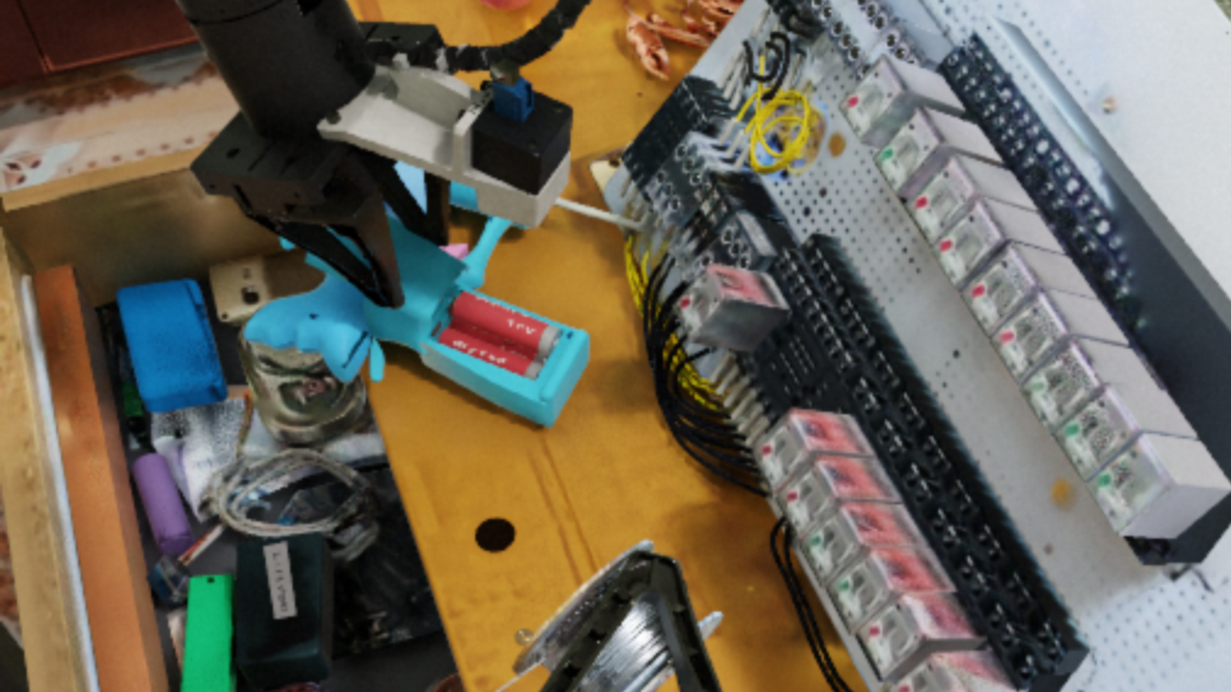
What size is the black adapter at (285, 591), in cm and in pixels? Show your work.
Real size ≈ 7.3 cm
Edge pixels: (285, 536), (285, 684)
Size in the image = 684 − 536 = 148 px
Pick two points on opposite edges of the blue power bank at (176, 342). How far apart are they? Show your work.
Real size ≈ 4.5 cm
Edge pixels: (129, 355), (211, 334)
Size in the image = √((211 − 129)² + (355 − 334)²) = 85 px
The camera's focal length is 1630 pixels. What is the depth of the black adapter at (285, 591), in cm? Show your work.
Distance = focal length × real size / size in the image = 1630 × 7.3 / 148 = 80.4 cm
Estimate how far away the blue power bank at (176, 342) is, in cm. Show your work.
Distance = focal length × real size / size in the image = 1630 × 4.5 / 85 = 86.3 cm
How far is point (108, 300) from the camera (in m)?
0.95
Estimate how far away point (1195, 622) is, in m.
0.58
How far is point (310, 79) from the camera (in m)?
0.63
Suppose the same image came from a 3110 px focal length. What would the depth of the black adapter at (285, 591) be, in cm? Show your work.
Distance = focal length × real size / size in the image = 3110 × 7.3 / 148 = 153.4 cm
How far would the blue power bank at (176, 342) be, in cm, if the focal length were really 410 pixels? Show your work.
Distance = focal length × real size / size in the image = 410 × 4.5 / 85 = 21.7 cm
